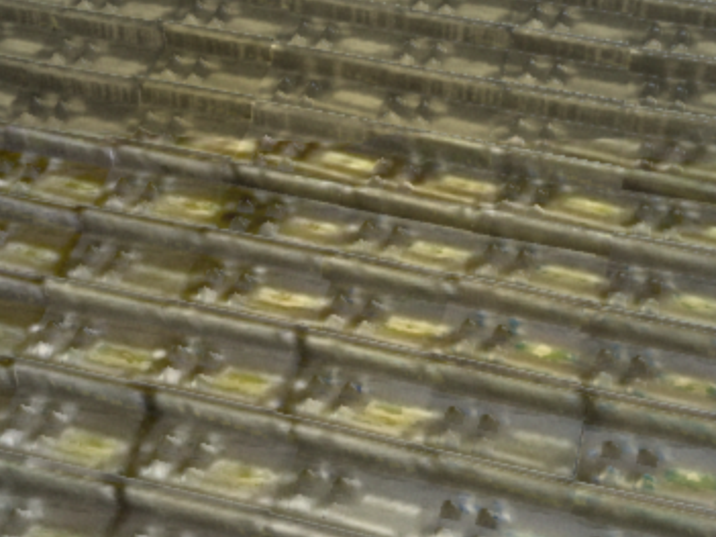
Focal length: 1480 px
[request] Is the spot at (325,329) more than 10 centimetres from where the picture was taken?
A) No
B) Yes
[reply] B
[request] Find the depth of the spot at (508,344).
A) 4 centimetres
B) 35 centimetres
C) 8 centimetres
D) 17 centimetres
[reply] D
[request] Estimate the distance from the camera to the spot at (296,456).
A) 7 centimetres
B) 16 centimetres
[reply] B
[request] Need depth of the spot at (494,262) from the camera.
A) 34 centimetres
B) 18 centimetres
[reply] B
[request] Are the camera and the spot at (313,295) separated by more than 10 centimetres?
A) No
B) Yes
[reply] B
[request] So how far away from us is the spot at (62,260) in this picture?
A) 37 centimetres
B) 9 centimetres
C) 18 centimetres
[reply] C
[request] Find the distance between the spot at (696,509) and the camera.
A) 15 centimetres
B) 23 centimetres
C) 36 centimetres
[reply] A
